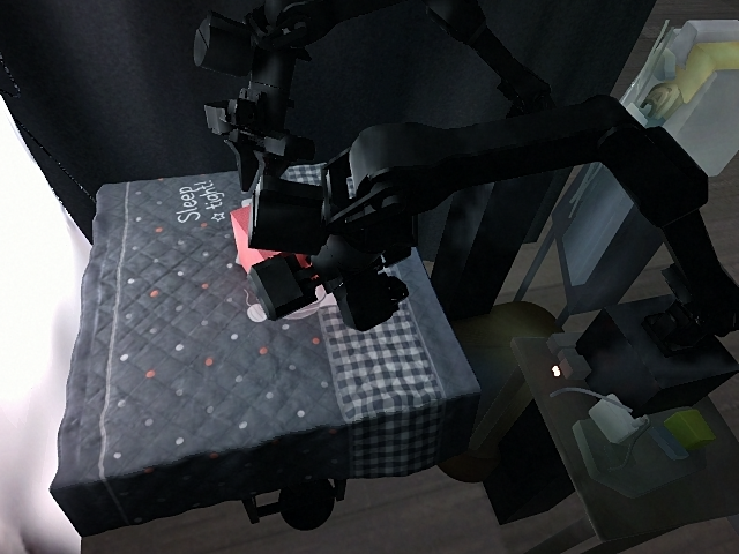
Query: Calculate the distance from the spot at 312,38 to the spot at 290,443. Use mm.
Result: 519
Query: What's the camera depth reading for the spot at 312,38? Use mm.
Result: 631
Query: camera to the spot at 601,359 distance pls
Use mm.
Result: 749
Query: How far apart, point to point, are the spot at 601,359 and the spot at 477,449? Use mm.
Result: 496
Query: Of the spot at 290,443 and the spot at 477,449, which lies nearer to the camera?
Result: spot at 290,443
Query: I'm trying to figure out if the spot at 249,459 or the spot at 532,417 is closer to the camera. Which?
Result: spot at 249,459
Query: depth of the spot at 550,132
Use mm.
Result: 375
